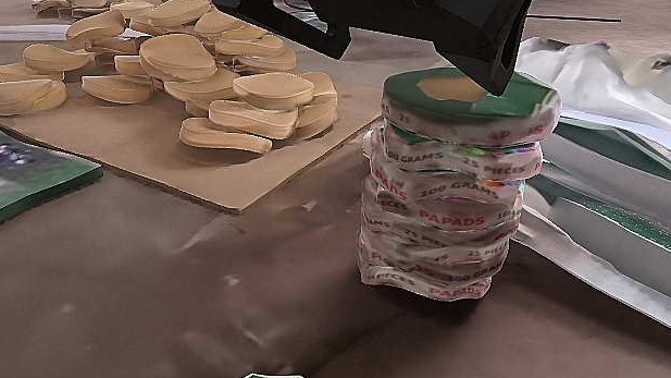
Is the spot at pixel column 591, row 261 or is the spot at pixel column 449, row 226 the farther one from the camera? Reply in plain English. The spot at pixel column 591, row 261 is the more distant one.
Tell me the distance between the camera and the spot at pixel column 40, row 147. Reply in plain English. The depth is 54.1 cm.
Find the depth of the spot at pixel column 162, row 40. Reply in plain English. Around 67.8 cm.
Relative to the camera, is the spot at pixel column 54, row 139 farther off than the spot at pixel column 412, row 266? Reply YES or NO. YES
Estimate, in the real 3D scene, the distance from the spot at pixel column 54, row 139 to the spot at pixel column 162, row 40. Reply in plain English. Just about 19.9 cm.
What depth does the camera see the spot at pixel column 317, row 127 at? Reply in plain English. 57.2 cm from the camera.
